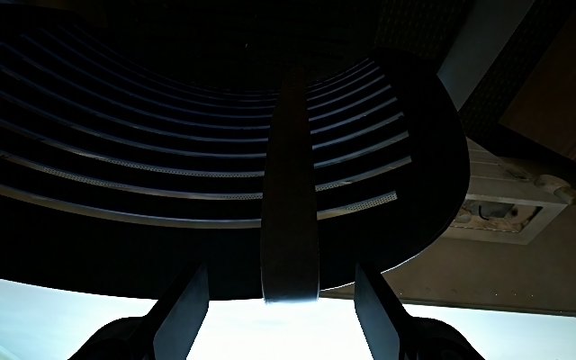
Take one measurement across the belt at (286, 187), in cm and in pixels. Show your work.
Physical size: about 3.7 cm
Endpoints: (262, 187), (314, 187)
Apparent size = 314 - 262 = 52 px
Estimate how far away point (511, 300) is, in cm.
41.1
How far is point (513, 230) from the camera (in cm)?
51.6
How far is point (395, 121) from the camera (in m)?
0.209
